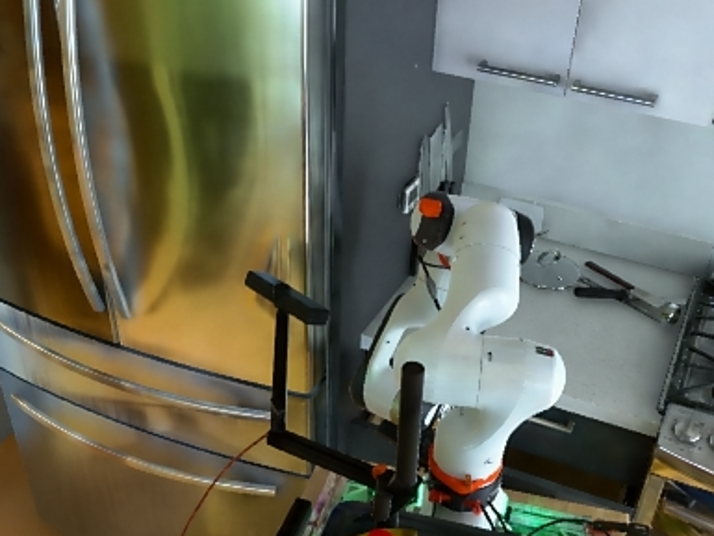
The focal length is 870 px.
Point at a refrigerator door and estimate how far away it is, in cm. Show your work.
Pixel: (164, 123)
Edge pixels: (72, 140), (328, 140)
Apparent size = 328 - 72 = 256 px
Real size ~ 46.5 cm
Distance from the camera = focal length * real size / apparent size = 870 * 46.5 / 256 = 158.0 cm
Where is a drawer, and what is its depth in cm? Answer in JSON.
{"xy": [616, 447], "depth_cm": 188.1}
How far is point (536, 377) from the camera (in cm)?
126.2
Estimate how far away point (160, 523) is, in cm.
227.5
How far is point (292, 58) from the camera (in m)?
1.416
